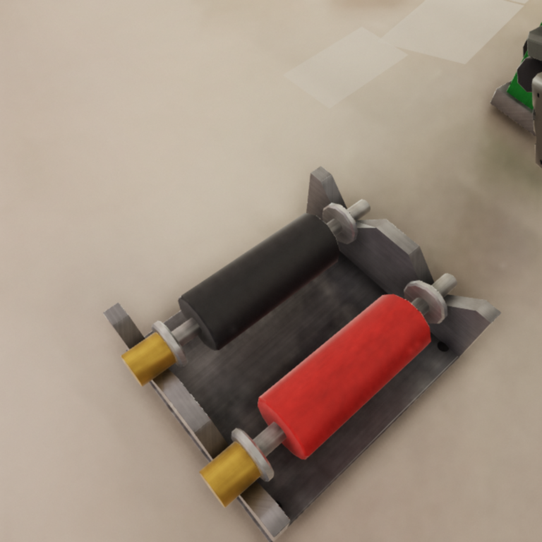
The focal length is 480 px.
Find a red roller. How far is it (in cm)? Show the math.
Location: (334, 375)
Edge pixels: (307, 357), (356, 411)
Size in pixels = √((356 - 307)² + (411 - 357)²) = 73 px
Physical size ≈ 2.6 cm
Depth = focal length · physical size / size in pixels = 480 · 2.6 / 73 = 17.1 cm
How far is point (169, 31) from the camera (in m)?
0.35
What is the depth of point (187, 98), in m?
0.31
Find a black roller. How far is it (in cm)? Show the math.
Location: (209, 306)
Edge pixels: (232, 261), (267, 314)
Size in pixels = √((267 - 232)² + (314 - 261)²) = 64 px
Physical size ≈ 2.6 cm
Depth = focal length · physical size / size in pixels = 480 · 2.6 / 64 = 19.5 cm
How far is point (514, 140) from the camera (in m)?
0.29
